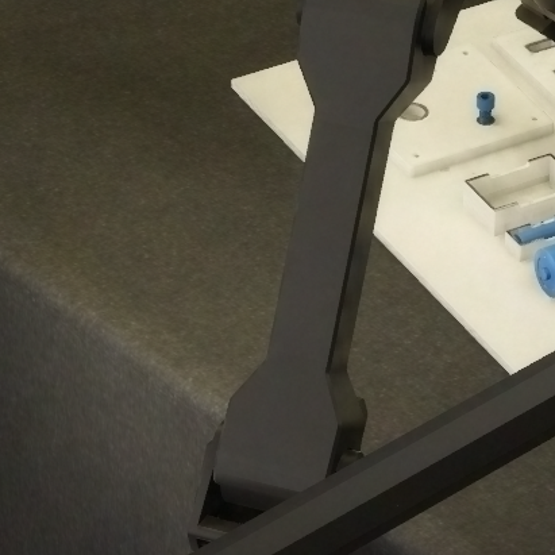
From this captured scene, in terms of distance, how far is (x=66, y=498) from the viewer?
3227mm

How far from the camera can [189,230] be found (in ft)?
10.52

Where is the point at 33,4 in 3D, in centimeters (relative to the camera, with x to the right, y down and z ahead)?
(-16.9, -18.8, 342.5)

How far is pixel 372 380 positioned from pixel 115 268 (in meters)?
0.20

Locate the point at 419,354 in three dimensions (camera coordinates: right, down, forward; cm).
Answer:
(8.9, 4.8, 309.7)

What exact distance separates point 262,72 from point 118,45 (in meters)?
0.11

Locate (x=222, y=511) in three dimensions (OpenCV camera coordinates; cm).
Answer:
(-3.2, 13.4, 285.8)

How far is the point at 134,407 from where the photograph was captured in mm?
3125

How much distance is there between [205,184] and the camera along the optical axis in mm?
3248

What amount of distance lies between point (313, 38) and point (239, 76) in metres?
0.56

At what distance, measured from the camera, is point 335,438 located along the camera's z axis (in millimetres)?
2798

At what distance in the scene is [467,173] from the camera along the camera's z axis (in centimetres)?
324.6

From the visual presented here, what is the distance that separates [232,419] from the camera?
110.86 inches

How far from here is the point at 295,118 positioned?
10.824ft

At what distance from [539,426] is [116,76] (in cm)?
206.3

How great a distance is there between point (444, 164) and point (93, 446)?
30.0 centimetres

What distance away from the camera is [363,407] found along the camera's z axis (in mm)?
2850
